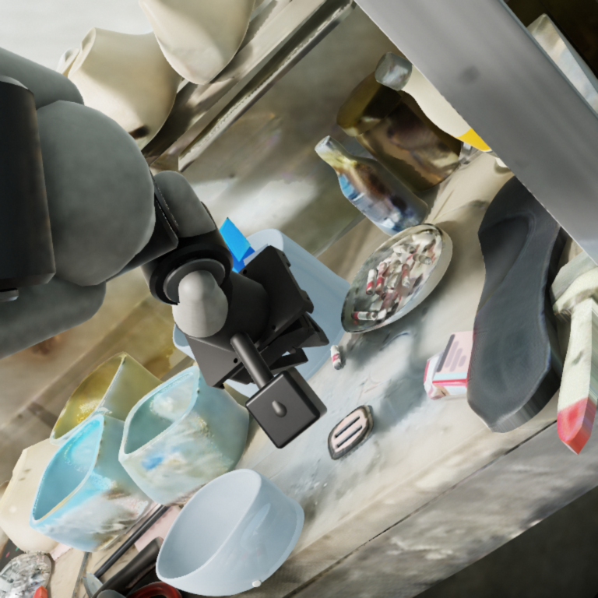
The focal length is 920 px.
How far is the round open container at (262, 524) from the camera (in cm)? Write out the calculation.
Actual span ≈ 10.0 cm
Edges: (191, 593), (271, 481)
Span in the image = sqrt((271 - 191)^2 + (593 - 481)^2) = 138 px
Distance from the camera = focal length * actual span / span in the image = 920 * 10.0 / 138 = 66.7 cm
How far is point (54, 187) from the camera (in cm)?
31.1
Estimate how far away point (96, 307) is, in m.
0.353
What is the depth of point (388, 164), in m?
0.871
